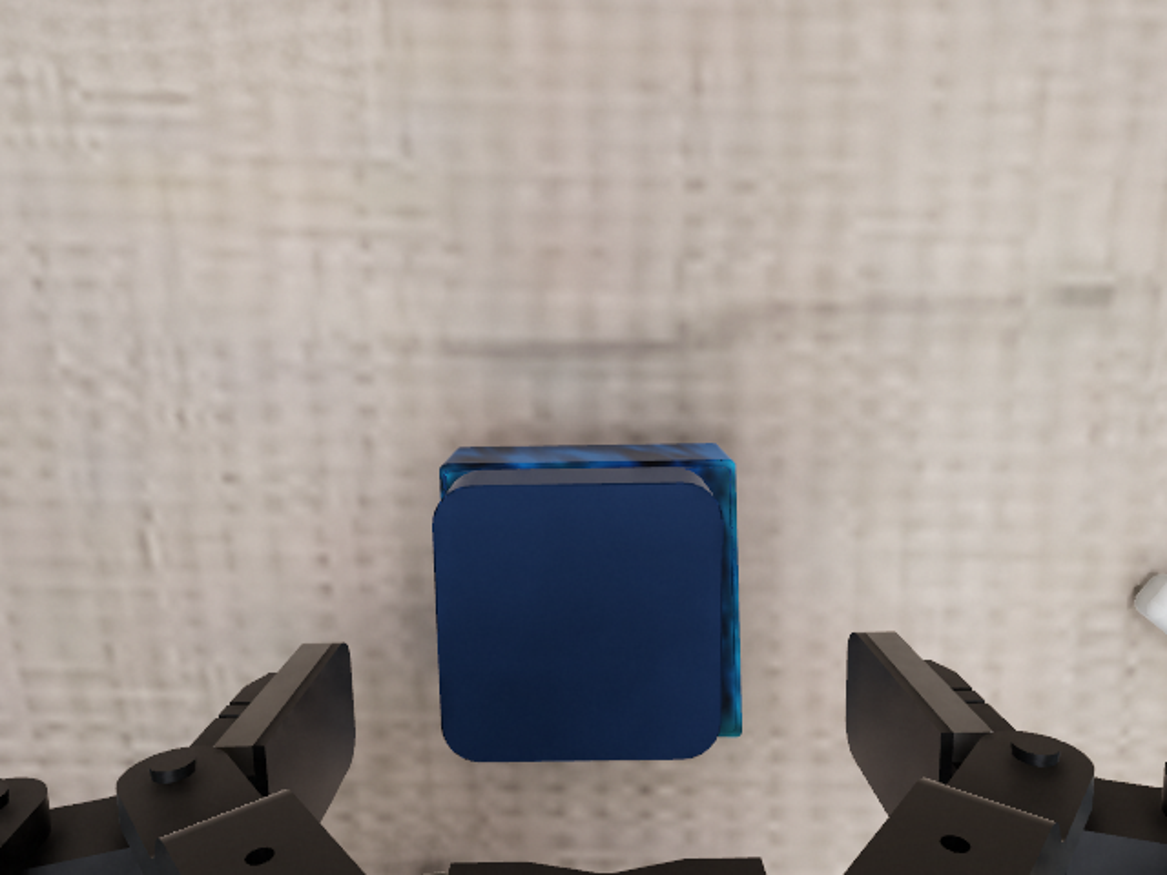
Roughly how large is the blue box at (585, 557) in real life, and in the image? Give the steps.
Actual size ≈ 6.8 cm
Opposite edges: (583, 444), (590, 761)
Size in pixels = √((590 − 583)² + (761 − 444)²) = 317 px
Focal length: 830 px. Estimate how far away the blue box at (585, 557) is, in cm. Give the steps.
Distance from the camera = focal length × actual size / size in pixels = 830 × 6.8 / 317 = 17.8 cm
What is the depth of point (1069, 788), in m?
0.090
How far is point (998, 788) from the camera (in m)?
0.090
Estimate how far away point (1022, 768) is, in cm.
9.4
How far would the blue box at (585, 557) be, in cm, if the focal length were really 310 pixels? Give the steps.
Distance from the camera = focal length × actual size / size in pixels = 310 × 6.8 / 317 = 6.6 cm
